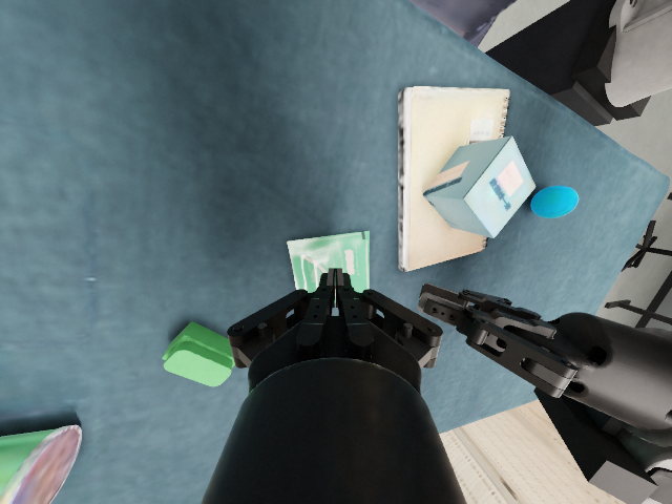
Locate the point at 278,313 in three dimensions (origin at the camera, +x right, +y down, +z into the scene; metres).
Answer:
(-0.037, 0.040, 0.127)

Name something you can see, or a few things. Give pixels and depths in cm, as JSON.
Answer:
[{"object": "light blue box", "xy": [476, 176], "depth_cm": 18.9}, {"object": "cream spiral notebook", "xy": [428, 234], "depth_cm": 26.6}, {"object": "green toy brick", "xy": [195, 351], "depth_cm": 19.0}, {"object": "blue ball", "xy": [553, 207], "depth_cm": 29.4}]

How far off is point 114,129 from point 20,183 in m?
0.075

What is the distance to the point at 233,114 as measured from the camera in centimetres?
16.9

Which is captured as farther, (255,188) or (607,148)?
(607,148)

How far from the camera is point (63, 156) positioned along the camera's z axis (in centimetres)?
14.5

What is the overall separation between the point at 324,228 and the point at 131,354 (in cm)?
24.1

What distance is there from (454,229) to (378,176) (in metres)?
0.140

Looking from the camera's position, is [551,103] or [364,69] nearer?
[364,69]

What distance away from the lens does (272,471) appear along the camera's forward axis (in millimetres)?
41

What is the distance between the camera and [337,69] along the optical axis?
184mm

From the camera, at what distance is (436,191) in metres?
0.225

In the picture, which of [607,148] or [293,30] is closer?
[293,30]

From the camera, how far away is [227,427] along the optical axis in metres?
0.270

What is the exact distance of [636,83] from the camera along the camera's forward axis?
0.265 m

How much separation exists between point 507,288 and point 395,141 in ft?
1.238

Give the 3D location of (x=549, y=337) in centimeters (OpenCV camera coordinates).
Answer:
(18.2, 7.3, 16.6)

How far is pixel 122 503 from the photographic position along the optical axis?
0.830 ft
